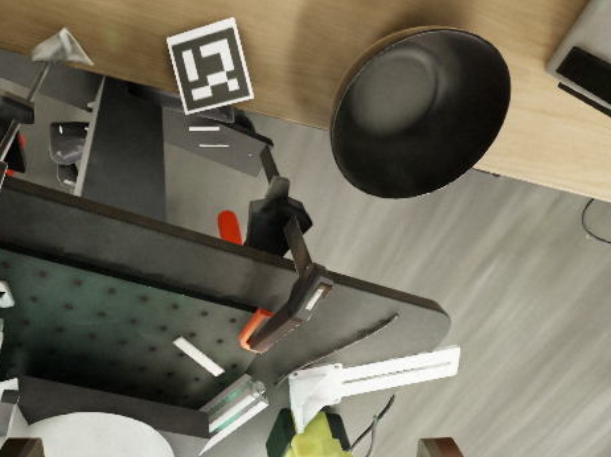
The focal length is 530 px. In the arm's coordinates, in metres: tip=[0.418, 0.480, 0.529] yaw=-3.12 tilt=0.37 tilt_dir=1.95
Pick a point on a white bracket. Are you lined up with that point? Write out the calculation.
White bracket: at (306, 390)
Going straight down, the gripper lands at: (175, 18)
Gap right in the picture ≈ 0.092 m
Gap up in the picture ≈ -0.278 m
Picture right, in the arm's axes = (cos(yaw), sin(yaw)) = (cos(-3.12), sin(-3.12)) = (-1.000, -0.022)
Picture up, in the arm's axes = (-sin(yaw), cos(yaw)) = (0.022, -1.000)
Move = gap right · picture right + gap up · picture up = 0.092 · (-1.000, -0.022) + (-0.278) · (0.022, -1.000) = (-0.098, 0.276) m
Goal = tip + move = (0.418, 0.480) + (-0.098, 0.276) = (0.320, 0.756) m
Length of the move = √((-0.098)² + 0.276²) = 0.293 m
Lined up (within 0.02 m)? 0.293 ≥ 0.02, so no
